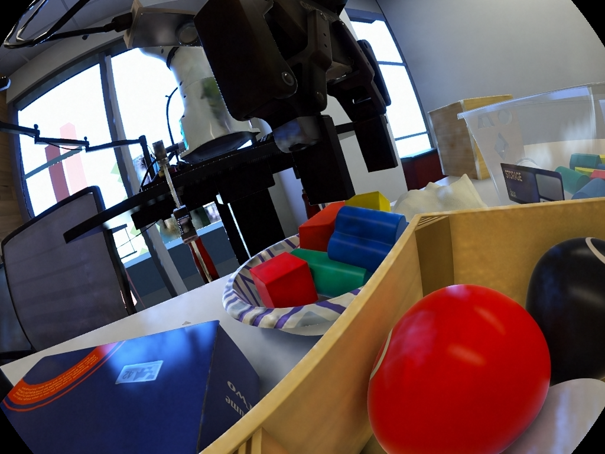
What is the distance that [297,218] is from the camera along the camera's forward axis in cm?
189.2

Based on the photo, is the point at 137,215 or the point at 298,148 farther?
the point at 137,215

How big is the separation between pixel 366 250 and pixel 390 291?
56mm

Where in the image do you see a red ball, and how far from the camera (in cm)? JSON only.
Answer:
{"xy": [461, 354], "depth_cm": 3.6}

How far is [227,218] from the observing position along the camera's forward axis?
116.6cm

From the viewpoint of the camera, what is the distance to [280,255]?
164mm

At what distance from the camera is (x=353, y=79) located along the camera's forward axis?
13.2 cm

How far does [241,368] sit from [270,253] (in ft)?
0.420

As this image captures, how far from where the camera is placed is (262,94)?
0.073 m

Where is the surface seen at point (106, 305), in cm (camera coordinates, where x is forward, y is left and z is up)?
(40.0, 44.2, -17.6)

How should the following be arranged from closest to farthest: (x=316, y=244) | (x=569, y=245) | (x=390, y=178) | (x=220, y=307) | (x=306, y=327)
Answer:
(x=569, y=245) → (x=306, y=327) → (x=316, y=244) → (x=220, y=307) → (x=390, y=178)

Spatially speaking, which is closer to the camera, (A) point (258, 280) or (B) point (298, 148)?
(B) point (298, 148)

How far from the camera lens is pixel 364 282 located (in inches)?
5.16

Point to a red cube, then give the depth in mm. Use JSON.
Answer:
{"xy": [280, 272], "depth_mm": 140}

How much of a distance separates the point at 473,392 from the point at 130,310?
0.566 meters

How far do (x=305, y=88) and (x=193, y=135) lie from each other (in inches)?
16.65

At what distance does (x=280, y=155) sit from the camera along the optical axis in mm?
437

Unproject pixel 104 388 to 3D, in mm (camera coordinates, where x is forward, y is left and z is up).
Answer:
(66, 89, -72)

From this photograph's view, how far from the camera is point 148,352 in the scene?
3.56 inches
